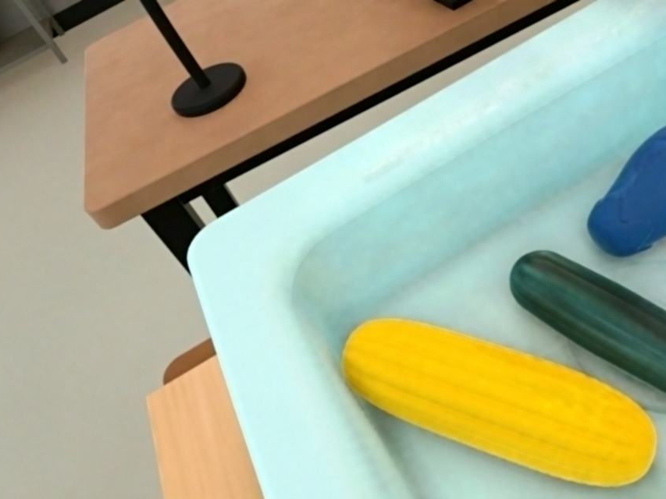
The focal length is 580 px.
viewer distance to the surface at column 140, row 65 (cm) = 63.1
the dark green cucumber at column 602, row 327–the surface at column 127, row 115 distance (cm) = 49.3
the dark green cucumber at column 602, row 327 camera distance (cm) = 17.6
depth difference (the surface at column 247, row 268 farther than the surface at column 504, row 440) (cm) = 3.6
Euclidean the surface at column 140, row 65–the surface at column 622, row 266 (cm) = 56.1
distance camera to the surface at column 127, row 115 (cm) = 55.6
